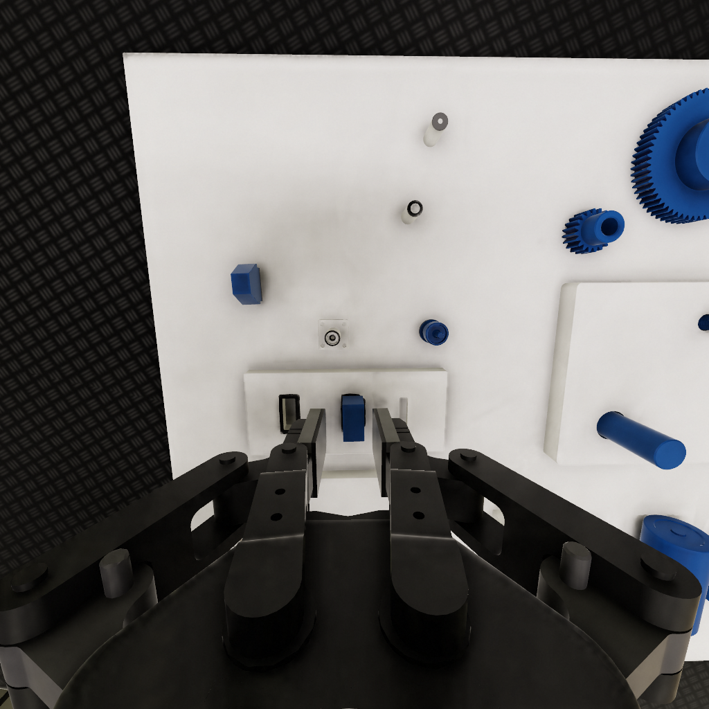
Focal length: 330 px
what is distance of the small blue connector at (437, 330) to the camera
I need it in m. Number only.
0.18

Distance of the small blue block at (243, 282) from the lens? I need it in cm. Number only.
16

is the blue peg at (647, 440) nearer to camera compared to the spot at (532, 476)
yes

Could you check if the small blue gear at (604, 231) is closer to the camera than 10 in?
yes

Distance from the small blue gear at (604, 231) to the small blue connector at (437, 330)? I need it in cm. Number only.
10

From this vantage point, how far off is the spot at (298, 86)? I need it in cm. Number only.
17

